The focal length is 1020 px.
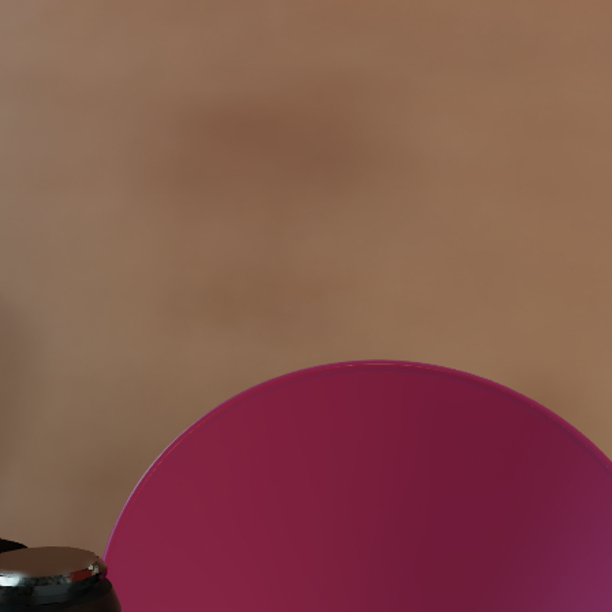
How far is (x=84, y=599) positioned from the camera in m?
0.062

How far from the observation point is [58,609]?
0.059 metres

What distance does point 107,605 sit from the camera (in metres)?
0.062

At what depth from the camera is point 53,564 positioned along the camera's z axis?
0.062 metres

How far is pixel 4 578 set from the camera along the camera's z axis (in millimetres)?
60

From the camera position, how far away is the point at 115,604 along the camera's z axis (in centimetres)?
6.3

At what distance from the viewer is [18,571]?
61mm
